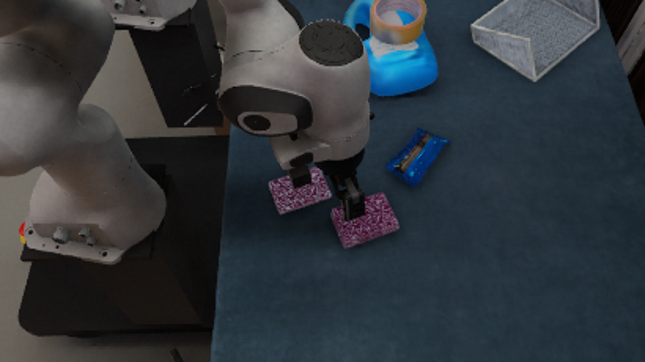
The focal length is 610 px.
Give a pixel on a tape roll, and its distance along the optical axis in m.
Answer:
[412, 0], 1.076 m

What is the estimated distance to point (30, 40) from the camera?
2.161ft

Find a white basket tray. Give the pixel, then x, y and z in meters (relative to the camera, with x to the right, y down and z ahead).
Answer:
(524, 24), at (0.397, -0.308, 1.180)

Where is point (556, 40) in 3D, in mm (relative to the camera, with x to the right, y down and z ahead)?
(449, -271, 1157)

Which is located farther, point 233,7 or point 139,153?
point 139,153

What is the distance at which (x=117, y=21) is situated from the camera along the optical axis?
3.945ft

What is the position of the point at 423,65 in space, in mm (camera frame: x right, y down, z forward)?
(177, -201, 1047)

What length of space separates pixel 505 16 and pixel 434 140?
35.1 centimetres

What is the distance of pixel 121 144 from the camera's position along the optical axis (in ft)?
2.733

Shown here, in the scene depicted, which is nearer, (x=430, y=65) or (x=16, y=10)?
(x=16, y=10)

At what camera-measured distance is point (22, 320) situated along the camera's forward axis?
4.876ft

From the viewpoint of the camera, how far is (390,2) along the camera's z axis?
3.580 feet

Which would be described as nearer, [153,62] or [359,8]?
[359,8]

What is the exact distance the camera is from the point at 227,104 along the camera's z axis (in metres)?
0.688

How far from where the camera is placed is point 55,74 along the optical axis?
665 mm

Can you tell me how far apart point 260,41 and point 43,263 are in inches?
44.80

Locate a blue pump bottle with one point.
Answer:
(394, 79)

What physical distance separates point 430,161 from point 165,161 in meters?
0.938

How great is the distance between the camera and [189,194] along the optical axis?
1.654 meters

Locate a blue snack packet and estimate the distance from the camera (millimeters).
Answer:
(403, 164), 1004 millimeters

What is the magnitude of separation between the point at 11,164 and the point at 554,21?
1.000 m
